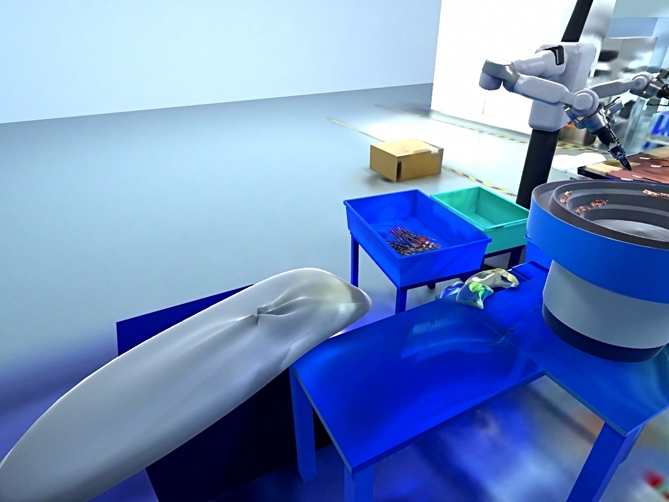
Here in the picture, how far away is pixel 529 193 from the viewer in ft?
7.121

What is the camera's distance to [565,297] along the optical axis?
40.23 inches

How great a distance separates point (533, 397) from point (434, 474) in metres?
0.548

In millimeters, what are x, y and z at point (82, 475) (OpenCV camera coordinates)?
(-457, 408, 733)

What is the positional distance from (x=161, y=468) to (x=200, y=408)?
42.0 centimetres

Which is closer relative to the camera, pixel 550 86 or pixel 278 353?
pixel 278 353

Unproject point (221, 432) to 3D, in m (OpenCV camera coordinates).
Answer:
(-0.321, 0.518, 1.150)

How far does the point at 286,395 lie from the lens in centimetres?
120.7

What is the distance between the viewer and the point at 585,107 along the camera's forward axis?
55.87 inches

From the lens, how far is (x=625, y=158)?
146.0 centimetres

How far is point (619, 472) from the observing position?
131.8 centimetres

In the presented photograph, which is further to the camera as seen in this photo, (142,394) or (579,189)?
(579,189)

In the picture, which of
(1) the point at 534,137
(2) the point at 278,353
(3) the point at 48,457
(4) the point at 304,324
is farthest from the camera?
(1) the point at 534,137

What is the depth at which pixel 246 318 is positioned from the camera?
104.6 cm

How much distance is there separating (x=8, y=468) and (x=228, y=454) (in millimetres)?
567

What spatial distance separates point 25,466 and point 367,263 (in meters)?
1.902

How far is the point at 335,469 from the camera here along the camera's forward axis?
52.76 inches
